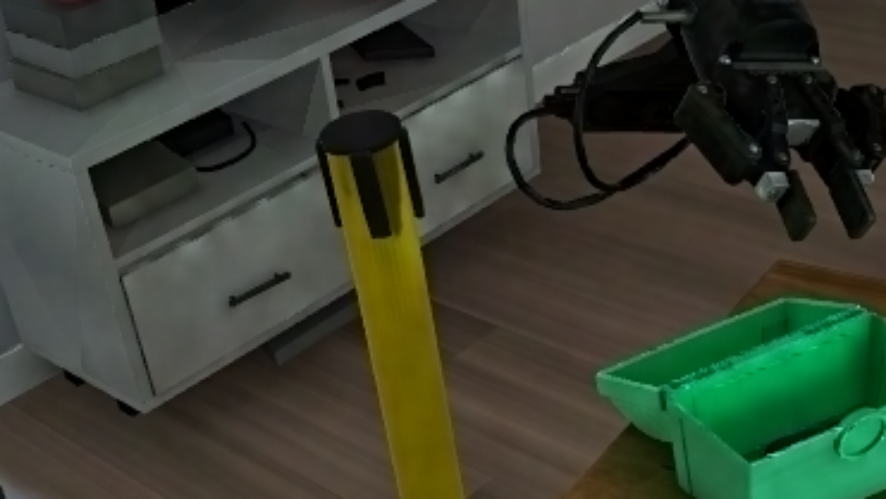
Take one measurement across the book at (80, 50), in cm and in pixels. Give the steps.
Actual span: about 25.2 cm
Edge pixels: (14, 56), (159, 43)
Span in the image = sqrt((159 - 14)^2 + (56 - 43)^2) = 146 px
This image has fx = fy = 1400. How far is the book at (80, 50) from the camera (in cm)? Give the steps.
Depth = focal length * actual span / span in the image = 1400 * 25.2 / 146 = 241.6 cm
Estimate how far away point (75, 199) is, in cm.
220.1
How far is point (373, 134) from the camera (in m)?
1.13
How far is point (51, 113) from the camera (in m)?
2.31
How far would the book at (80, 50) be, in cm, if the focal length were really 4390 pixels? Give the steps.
Depth = focal length * actual span / span in the image = 4390 * 25.2 / 146 = 757.7 cm
